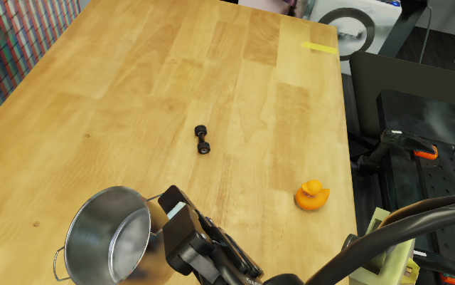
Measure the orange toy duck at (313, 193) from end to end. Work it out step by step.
True span ≈ 4.9 cm
Opposite edges: (302, 208), (321, 183)
Span in the image = sqrt((321 - 302)^2 + (208 - 183)^2) = 31 px
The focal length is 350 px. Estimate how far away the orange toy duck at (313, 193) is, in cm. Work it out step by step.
Depth = focal length * true span / span in the image = 350 * 4.9 / 31 = 55.3 cm
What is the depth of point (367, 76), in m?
1.256
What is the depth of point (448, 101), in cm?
123.6
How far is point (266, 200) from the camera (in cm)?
53.6
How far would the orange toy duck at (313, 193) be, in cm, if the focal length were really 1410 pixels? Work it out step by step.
Depth = focal length * true span / span in the image = 1410 * 4.9 / 31 = 222.9 cm
